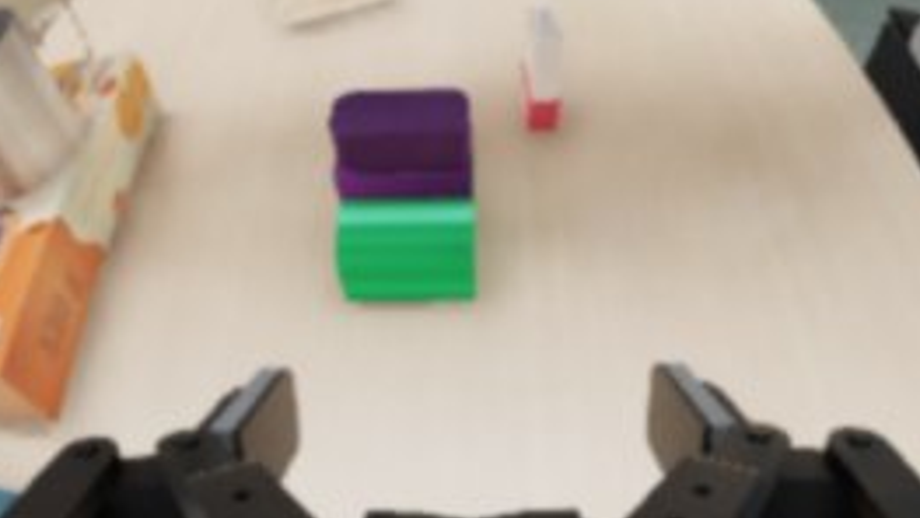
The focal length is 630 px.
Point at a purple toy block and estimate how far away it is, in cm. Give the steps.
Position in the image: (393, 124)
Edge pixels: (332, 143), (471, 143)
Size in the image = 471 - 332 = 139 px
Actual size: about 5.9 cm
Distance from the camera = focal length * actual size / size in the image = 630 * 5.9 / 139 = 26.7 cm
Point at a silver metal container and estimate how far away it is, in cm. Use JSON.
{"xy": [22, 120], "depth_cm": 24.9}
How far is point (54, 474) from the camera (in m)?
0.08
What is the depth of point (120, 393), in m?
0.27
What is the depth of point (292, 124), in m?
0.37
